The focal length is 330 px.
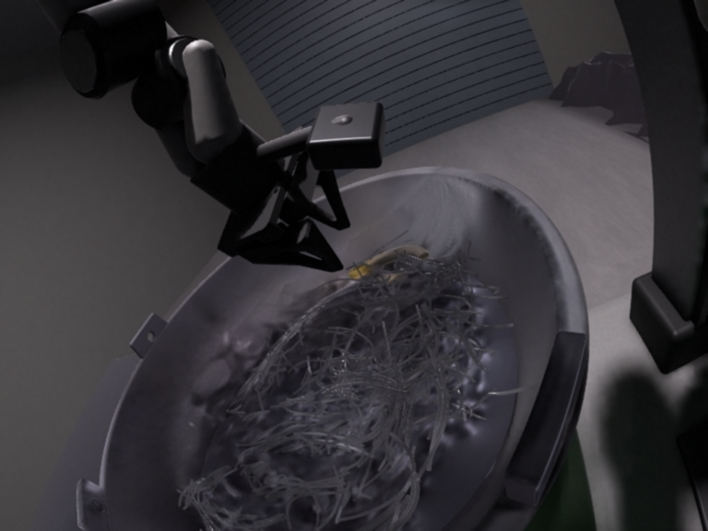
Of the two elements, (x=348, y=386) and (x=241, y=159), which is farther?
(x=348, y=386)

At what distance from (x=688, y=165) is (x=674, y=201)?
0.191 feet

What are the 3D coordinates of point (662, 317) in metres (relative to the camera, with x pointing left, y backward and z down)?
(-0.391, -0.284, 0.066)

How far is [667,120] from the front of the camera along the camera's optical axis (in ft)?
0.634

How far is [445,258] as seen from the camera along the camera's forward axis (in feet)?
0.976

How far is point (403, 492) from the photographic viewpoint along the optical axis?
112 millimetres

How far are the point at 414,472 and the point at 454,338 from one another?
0.395 ft

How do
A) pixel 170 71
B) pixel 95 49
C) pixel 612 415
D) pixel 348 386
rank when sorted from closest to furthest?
pixel 95 49
pixel 170 71
pixel 348 386
pixel 612 415

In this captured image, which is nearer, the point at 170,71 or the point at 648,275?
the point at 170,71

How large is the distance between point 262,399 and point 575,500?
0.288m

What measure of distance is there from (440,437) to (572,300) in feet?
0.259

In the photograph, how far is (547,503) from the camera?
0.166 metres

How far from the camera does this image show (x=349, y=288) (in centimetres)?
37.7

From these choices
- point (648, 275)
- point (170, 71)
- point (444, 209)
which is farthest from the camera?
point (648, 275)

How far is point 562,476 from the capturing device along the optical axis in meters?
0.177

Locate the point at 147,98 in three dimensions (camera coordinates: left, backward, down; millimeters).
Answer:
(137, -169, -111)

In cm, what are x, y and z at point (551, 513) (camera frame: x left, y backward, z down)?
(-14.1, -15.8, 17.8)

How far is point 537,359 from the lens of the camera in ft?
0.436

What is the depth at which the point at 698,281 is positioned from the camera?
22.3cm

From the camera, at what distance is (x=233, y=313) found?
380 mm

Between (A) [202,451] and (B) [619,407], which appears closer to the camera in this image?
(A) [202,451]

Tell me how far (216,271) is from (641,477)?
577 mm

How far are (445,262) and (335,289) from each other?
0.149 metres
